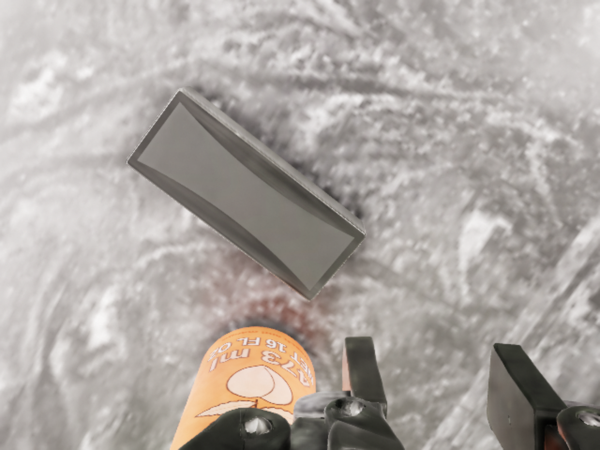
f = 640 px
alignment move for the surface at (206,141)? Use m. 0.085 metres left; 0.048 metres up
The surface at (151,144): how do the jaws need to move on all three axes to get there? Use m. 0.112 metres left; 0.046 metres up; 0.154 metres forward
What is the remaining forward travel for the fingers to reach the surface at (289,243)? Use m. Roughly 0.157 metres
If the gripper moves 0.065 metres in the direction it points, is it still short of the surface at (206,141), or not? Yes
On which side, left or right, of the fingers is the surface at (289,243)? Left
